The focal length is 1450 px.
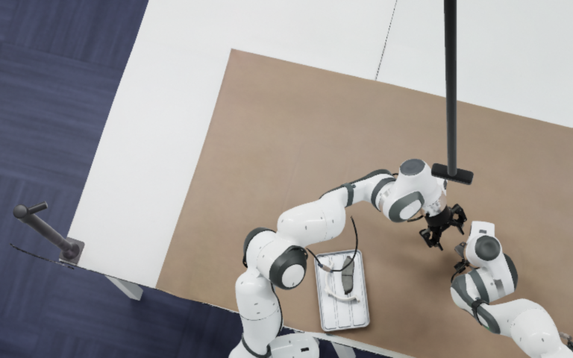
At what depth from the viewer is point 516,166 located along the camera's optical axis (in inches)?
171.52

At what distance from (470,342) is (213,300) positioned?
2.548 feet

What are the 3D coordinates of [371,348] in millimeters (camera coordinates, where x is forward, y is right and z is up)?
(4259, 252, -500)

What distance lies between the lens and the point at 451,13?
2.455 m

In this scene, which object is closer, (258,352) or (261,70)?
(258,352)

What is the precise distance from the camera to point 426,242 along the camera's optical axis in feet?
13.611

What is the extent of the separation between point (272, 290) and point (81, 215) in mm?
905

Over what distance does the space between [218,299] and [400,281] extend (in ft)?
1.794

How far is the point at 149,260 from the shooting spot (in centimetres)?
440.9

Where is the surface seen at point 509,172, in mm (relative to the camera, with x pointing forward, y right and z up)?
(4354, 671, 19)

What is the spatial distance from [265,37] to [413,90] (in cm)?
50.4

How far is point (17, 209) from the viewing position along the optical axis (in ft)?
13.131

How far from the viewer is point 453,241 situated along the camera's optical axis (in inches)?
169.94

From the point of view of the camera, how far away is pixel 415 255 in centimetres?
431.8

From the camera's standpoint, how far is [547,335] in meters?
3.603

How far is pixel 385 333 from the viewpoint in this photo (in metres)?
4.265

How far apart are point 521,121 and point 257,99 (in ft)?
2.689

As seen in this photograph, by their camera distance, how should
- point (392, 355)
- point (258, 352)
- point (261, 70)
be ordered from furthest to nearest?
point (261, 70) > point (392, 355) > point (258, 352)

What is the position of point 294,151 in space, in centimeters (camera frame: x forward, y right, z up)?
(445.0, 2.4, 8.6)

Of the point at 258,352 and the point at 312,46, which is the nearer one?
the point at 258,352

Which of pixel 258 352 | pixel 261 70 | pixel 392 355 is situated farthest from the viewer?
pixel 261 70

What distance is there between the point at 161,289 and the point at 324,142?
67.0 centimetres

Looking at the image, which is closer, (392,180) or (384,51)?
(392,180)
